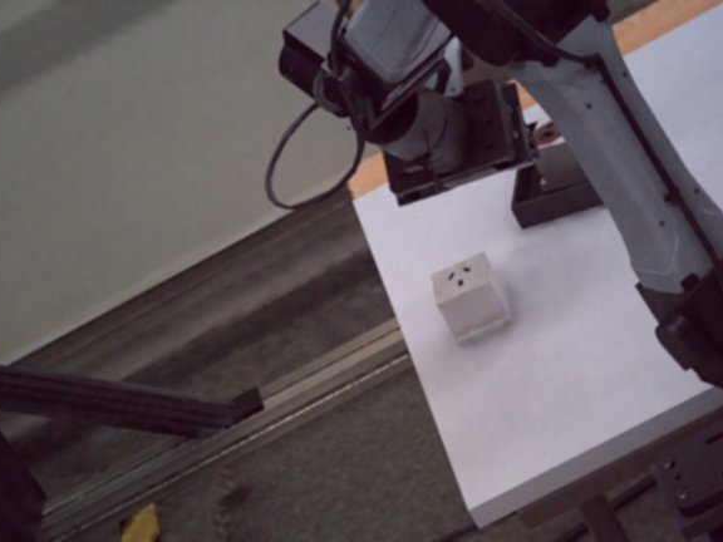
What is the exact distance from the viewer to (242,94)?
140.76 inches

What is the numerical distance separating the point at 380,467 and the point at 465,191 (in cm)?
87.7

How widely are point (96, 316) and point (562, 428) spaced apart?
5.437 ft

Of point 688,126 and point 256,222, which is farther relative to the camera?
point 256,222

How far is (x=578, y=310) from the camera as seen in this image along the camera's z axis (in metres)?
2.219

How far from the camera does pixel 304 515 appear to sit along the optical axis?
3255mm

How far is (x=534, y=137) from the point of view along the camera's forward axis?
235.2cm

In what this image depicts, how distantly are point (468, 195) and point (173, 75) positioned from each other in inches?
46.41

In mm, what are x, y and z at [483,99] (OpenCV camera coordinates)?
(93, -131, 2179)

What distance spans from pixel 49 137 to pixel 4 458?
453 mm

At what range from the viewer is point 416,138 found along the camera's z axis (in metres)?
2.104

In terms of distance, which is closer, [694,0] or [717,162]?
[717,162]

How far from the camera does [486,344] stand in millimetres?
2241

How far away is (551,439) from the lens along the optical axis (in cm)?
210.7

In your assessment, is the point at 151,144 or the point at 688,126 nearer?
the point at 688,126

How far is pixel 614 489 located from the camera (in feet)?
9.945

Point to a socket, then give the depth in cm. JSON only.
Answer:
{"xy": [473, 314], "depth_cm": 224.1}

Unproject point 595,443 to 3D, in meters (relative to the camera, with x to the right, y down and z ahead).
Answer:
(0.170, 0.126, 2.079)
